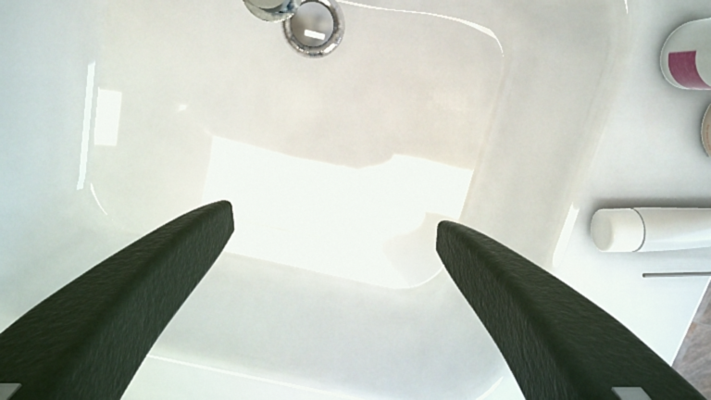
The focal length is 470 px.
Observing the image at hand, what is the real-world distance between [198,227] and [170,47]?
32.8cm

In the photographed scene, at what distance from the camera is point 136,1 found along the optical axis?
1.326 ft

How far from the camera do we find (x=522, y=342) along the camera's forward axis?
0.353 ft

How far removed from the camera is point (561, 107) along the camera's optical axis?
1.100ft

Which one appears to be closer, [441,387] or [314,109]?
[441,387]

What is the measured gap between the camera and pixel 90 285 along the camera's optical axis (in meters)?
0.109

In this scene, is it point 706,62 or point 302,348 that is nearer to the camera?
point 706,62

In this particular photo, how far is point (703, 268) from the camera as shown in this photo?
322 millimetres

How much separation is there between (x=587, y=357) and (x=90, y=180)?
1.506 ft

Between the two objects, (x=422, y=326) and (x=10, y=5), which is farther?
(x=422, y=326)

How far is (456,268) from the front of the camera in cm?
15.1

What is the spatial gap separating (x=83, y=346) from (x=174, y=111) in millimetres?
373

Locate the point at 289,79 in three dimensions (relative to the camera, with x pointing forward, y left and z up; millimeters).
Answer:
(424, 59, 108)

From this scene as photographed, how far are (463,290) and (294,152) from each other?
1.029 ft

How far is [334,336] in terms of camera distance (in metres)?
0.399

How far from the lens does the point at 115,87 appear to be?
16.59 inches

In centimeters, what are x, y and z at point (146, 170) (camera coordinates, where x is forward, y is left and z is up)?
(44.2, 19.5, 2.7)
